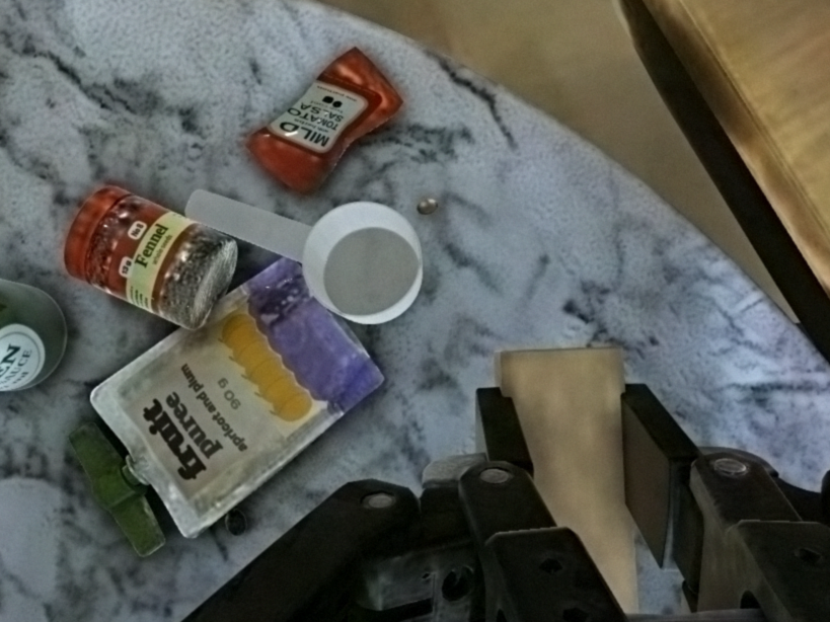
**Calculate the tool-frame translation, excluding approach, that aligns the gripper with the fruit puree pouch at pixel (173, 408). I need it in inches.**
5.2 to the left, then 2.5 down

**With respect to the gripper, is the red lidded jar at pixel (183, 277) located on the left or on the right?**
left

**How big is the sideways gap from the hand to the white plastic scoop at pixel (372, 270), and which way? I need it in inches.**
1.9 to the left

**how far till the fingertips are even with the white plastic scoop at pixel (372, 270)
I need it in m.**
0.193

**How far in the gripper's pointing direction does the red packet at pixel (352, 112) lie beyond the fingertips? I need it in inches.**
8.3

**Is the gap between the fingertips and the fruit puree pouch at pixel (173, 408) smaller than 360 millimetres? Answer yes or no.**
yes

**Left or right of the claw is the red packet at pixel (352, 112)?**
left

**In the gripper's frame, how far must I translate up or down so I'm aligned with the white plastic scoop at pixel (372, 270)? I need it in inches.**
0.4 down

